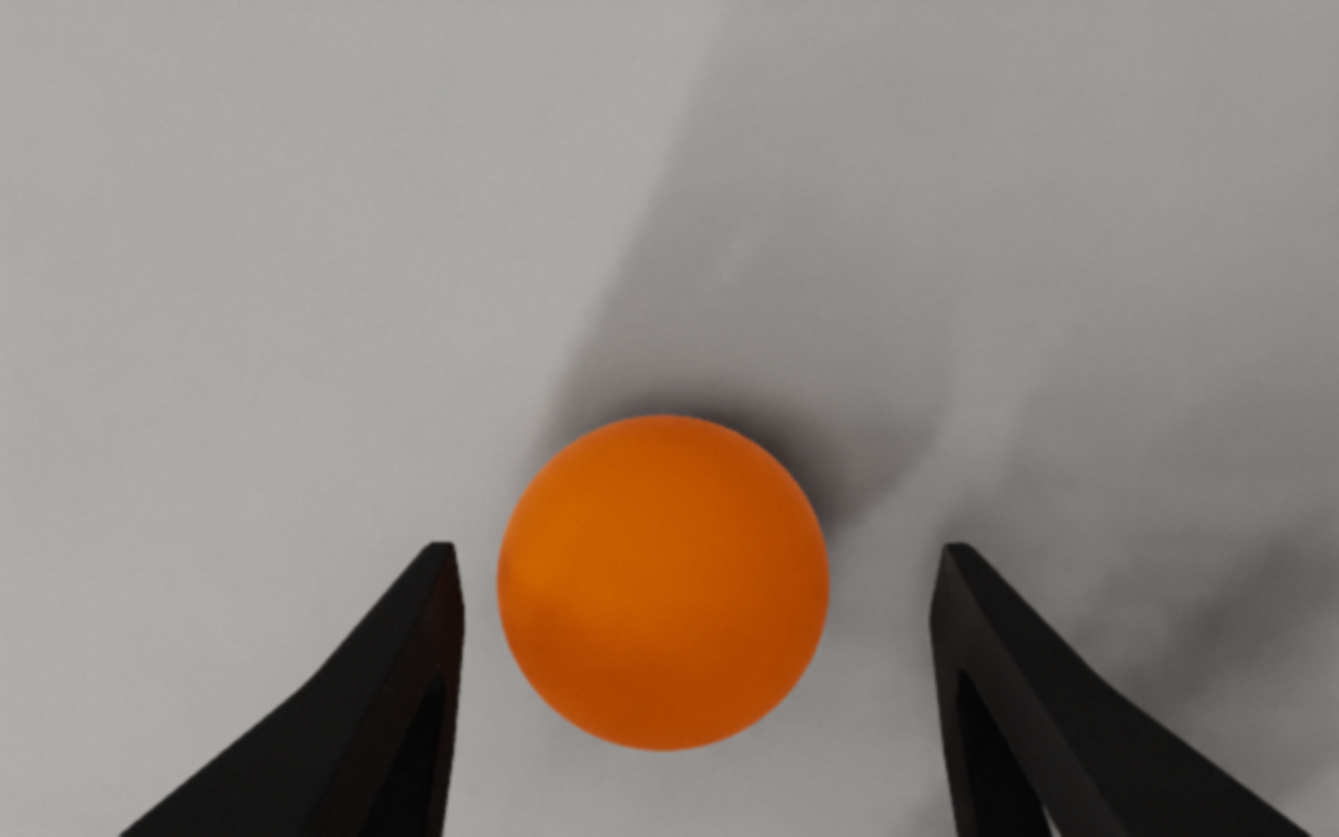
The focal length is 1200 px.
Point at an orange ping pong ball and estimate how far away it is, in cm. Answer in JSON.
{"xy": [611, 570], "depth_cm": 12.9}
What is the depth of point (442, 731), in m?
0.14
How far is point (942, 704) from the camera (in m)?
0.14
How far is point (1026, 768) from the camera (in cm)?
11.4
